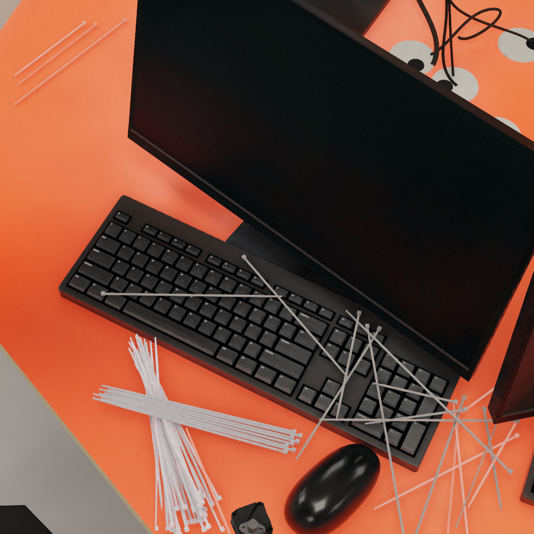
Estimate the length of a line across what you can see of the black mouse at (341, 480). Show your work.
Physical size ≈ 11.3 cm
Edge pixels: (292, 530), (372, 450)
Size in pixels = √((372 - 292)² + (530 - 450)²) = 113 px
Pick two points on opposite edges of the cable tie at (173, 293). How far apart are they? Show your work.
Physical size ≈ 19.4 cm
Edge pixels: (100, 293), (281, 295)
Size in pixels = √((281 - 100)² + (295 - 293)²) = 181 px
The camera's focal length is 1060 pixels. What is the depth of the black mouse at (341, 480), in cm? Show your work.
Distance = focal length · physical size / size in pixels = 1060 · 11.3 / 113 = 106.0 cm
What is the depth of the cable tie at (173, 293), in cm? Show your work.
Distance = focal length · physical size / size in pixels = 1060 · 19.4 / 181 = 113.6 cm
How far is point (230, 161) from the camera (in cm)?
110.1
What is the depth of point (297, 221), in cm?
108.5
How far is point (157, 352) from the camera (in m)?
1.106
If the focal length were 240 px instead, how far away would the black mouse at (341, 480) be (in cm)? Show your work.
Distance = focal length · physical size / size in pixels = 240 · 11.3 / 113 = 24.0 cm
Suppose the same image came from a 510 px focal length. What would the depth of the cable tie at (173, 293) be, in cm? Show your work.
Distance = focal length · physical size / size in pixels = 510 · 19.4 / 181 = 54.7 cm
